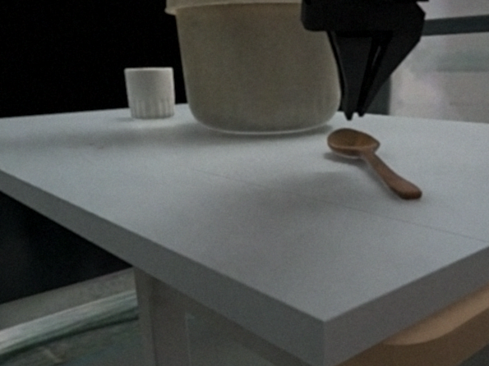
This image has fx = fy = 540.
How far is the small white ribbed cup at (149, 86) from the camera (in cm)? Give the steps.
Real size ≈ 6.9 cm
Edge pixels: (148, 68), (151, 119)
Size in the image = √((151 − 148)² + (119 − 68)²) = 51 px
Depth = focal length × real size ÷ size in the image = 540 × 6.9 ÷ 51 = 73.1 cm
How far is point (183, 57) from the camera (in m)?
0.583
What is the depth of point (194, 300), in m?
0.824
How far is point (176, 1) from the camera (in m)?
0.542
